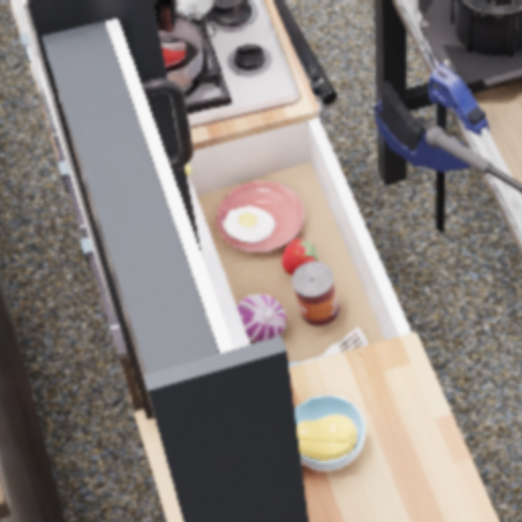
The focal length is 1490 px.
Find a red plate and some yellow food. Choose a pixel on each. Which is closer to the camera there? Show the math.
Red plate: pixel (281, 196), depth ≈ 169.0 cm
Yellow food: pixel (344, 435), depth ≈ 138.2 cm
Comparison: 138.2 < 169.0
Closer: yellow food
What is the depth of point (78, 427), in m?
2.07
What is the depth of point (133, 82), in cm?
100.3
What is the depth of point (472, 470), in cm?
140.8
